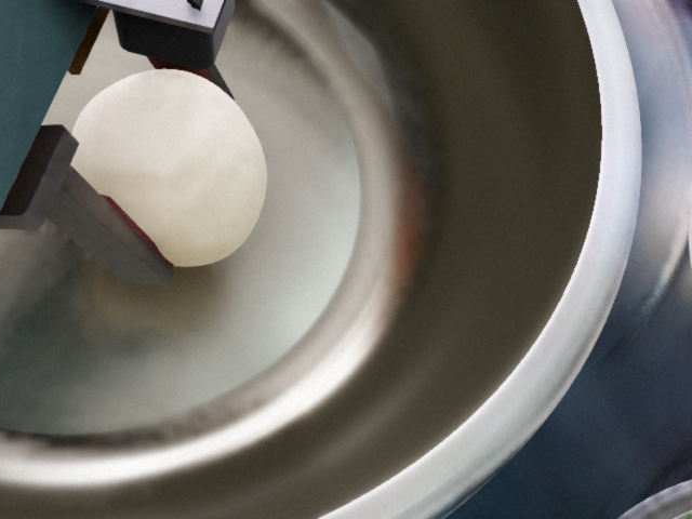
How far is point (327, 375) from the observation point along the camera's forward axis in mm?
280

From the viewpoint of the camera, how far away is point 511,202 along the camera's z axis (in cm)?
27.4

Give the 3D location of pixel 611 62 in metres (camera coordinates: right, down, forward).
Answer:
(0.088, -0.065, 0.254)

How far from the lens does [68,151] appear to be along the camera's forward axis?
0.184 meters

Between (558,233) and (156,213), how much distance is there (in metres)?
0.125

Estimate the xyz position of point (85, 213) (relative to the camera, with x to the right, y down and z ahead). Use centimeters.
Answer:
(-7.0, -1.2, 20.8)

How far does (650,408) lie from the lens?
0.321 metres

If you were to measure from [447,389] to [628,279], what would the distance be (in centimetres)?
15.8

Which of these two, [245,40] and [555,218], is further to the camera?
[245,40]

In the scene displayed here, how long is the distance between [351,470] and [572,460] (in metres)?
0.130

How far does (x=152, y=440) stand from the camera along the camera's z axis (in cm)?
26.0

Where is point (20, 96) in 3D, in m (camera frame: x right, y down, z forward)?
(-0.070, -0.035, 0.166)

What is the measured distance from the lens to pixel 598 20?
0.262m

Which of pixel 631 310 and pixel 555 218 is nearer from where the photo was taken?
pixel 555 218

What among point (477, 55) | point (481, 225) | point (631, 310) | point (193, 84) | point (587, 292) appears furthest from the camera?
point (631, 310)

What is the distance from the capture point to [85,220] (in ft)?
0.695

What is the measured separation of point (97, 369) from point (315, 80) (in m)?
0.159

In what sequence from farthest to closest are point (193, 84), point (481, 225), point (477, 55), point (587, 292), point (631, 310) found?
point (631, 310) → point (477, 55) → point (481, 225) → point (193, 84) → point (587, 292)

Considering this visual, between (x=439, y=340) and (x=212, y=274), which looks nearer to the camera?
(x=439, y=340)

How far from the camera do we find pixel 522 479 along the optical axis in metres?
0.294

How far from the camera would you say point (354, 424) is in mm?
250

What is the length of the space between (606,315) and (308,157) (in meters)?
0.156

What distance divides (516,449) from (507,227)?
10.1 centimetres
